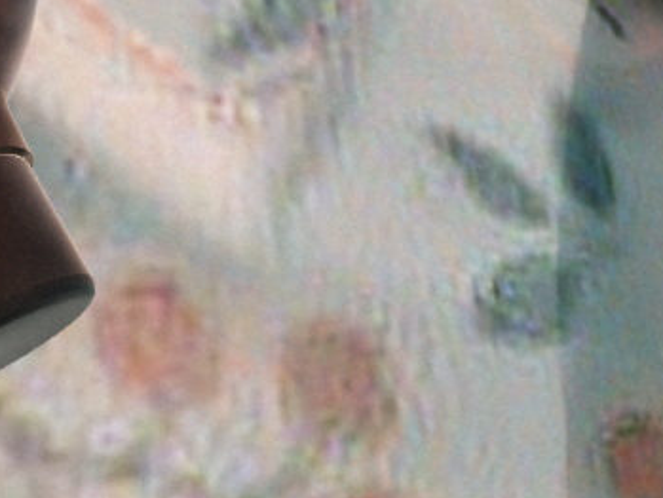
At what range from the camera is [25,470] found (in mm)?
171

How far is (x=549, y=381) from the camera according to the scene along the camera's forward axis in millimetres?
229

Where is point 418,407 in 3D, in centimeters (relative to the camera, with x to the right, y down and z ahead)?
(1.4, 2.5, 21.1)

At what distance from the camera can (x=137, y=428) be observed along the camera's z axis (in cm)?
18.3

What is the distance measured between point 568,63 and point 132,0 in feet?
0.314

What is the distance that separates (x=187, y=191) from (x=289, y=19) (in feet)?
0.143

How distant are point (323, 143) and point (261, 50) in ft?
0.062

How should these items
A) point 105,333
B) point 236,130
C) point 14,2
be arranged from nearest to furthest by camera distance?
point 14,2
point 105,333
point 236,130

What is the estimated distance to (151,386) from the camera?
0.612ft

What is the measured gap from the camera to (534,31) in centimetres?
26.6

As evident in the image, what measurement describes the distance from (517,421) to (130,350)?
70mm

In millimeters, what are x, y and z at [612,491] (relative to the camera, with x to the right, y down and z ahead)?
(48, 41, 227)

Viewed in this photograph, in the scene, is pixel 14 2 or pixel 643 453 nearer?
pixel 14 2

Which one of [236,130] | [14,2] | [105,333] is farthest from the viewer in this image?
[236,130]

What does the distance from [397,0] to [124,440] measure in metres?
0.107

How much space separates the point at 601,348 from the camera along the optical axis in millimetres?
239

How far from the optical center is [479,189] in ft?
0.785

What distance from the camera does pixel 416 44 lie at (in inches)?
9.69

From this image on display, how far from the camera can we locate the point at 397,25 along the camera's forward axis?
0.246 meters

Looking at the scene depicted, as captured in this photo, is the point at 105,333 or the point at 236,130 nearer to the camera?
the point at 105,333

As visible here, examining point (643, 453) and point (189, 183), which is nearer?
point (189, 183)

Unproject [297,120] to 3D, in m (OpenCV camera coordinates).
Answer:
(-0.006, -0.021, 0.222)

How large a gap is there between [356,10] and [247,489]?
95 millimetres
